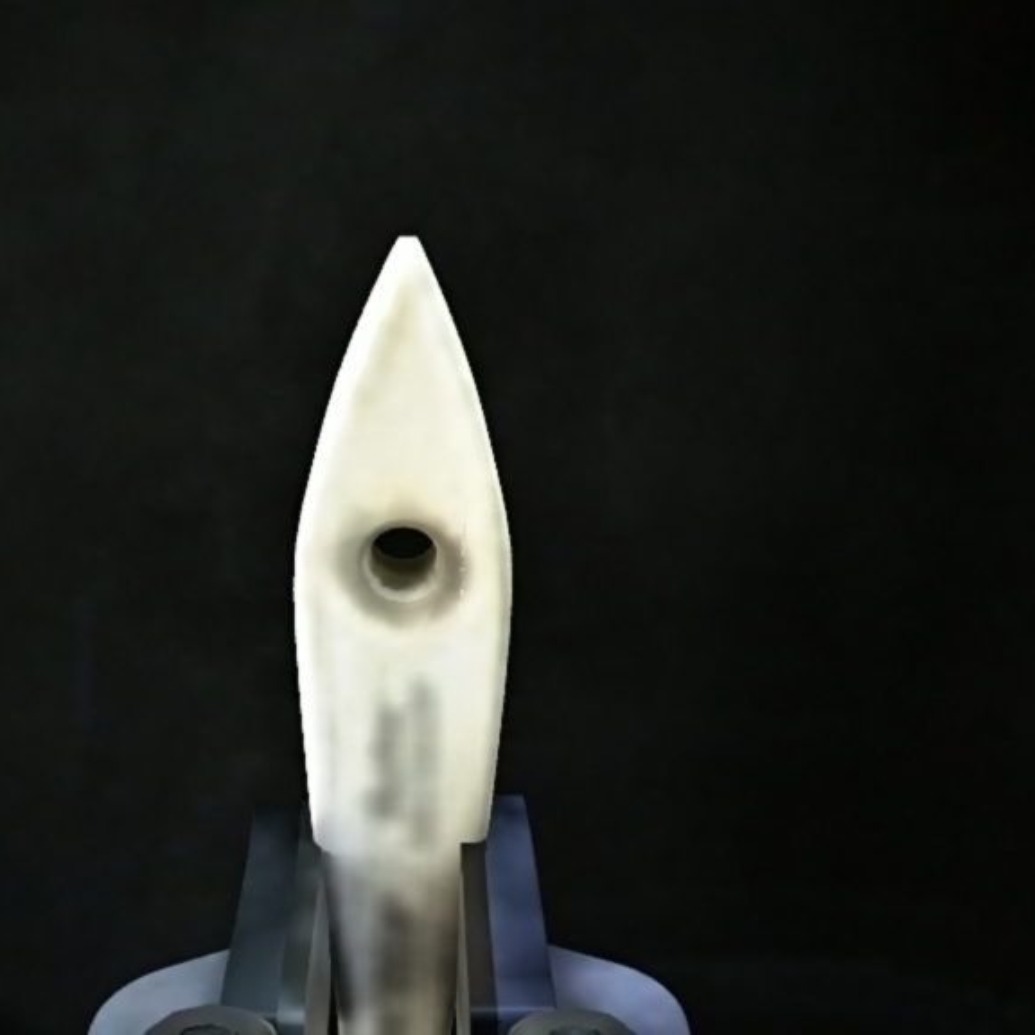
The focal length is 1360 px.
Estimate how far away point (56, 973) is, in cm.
21.0
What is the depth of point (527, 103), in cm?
16.8
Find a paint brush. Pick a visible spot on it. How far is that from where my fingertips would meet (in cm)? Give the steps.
Where the fingertips would meet: at (392, 880), depth: about 15.2 cm
Paint brush: at (385, 633), depth: about 13.2 cm
Ahead = object depth - fingertip depth = 13.2 - 15.2 = -2.0 cm
Right of the fingertips: about -0.1 cm
Down from the fingertips: about -2.9 cm
Total distance = sqrt(ahead^2 + right^2 + down^2) = sqrt((-2.0)^2 + (-0.1)^2 + (-2.9)^2) = 3.5 cm
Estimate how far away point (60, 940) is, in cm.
20.8
